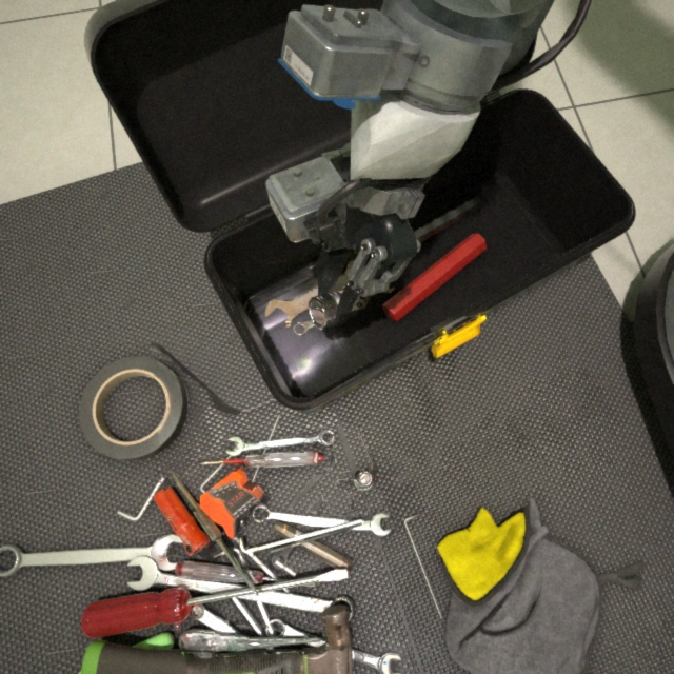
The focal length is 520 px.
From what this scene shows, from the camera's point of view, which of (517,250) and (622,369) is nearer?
(622,369)

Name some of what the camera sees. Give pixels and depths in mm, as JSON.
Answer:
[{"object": "large chrome socket", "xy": [329, 302], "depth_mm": 451}, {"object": "brown cold chisel", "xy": [309, 548], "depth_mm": 505}, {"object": "long screwdriver", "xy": [110, 617], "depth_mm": 472}]

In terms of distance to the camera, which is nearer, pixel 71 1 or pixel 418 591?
pixel 418 591

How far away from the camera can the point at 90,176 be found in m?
0.65

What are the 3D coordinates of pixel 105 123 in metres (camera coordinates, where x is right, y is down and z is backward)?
(-0.302, -0.279, -0.674)

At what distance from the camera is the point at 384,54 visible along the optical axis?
0.25 metres

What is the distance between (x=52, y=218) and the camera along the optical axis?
24.79 inches

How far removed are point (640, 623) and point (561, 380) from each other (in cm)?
24.3

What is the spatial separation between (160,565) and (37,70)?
0.66m

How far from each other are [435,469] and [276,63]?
1.360 feet

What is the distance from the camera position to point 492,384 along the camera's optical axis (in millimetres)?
566

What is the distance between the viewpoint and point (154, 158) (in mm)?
442

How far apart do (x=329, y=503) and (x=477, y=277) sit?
30.4 centimetres

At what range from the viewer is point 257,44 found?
0.42 m

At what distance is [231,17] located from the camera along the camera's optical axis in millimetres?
397

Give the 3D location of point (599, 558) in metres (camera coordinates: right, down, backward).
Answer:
(0.262, 0.221, -0.514)

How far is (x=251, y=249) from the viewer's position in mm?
518

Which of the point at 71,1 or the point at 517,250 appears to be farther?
the point at 71,1
